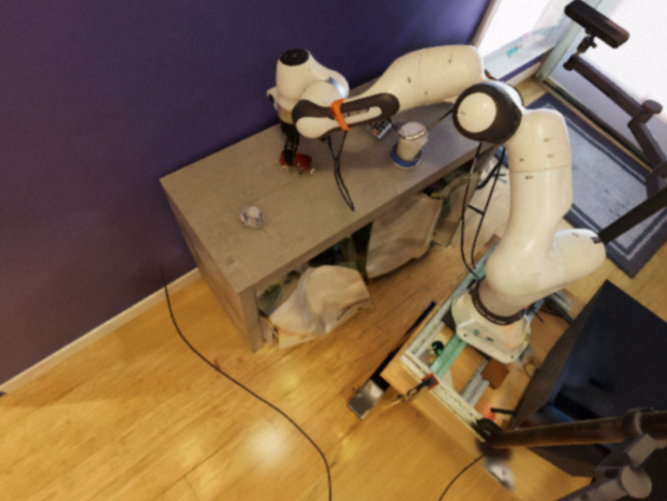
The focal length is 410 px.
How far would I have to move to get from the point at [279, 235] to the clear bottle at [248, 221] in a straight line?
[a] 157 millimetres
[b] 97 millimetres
[b] 97 millimetres
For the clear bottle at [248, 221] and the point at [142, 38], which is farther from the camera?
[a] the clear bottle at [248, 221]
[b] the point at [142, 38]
[a] the clear bottle at [248, 221]
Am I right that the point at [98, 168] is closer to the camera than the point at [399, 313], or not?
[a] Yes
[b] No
[a] Yes
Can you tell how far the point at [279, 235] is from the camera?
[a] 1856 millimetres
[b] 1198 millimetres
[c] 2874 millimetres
[b] 1198 millimetres
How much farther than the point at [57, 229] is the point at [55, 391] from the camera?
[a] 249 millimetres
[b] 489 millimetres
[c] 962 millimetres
[b] 489 millimetres
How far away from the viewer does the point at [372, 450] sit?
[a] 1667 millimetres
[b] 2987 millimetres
[a] 1667 millimetres
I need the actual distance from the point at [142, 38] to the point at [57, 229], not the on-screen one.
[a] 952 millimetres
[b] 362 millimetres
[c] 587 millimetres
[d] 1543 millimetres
[c] 587 millimetres
